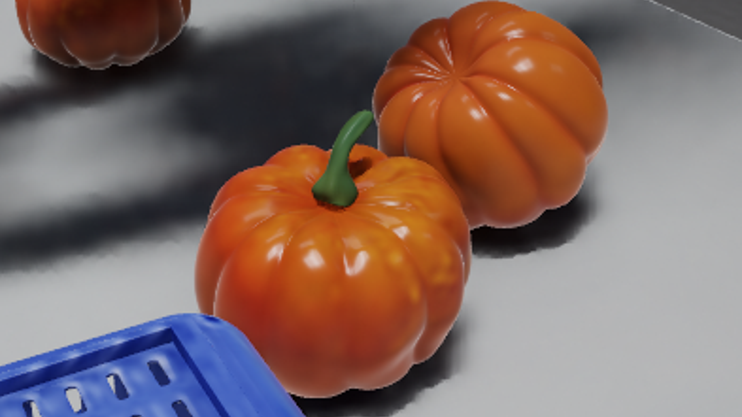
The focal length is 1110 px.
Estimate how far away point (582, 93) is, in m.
0.364
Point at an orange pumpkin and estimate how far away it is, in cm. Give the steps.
Location: (295, 248)
Edges: (242, 171), (435, 348)
Apparent span = sqrt((435 - 242)^2 + (348 - 171)^2) = 262 px
Actual span: about 7.9 cm
Depth = focal length * actual span / apparent span = 1110 * 7.9 / 262 = 33.5 cm
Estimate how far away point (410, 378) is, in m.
0.344
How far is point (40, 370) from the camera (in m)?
0.189
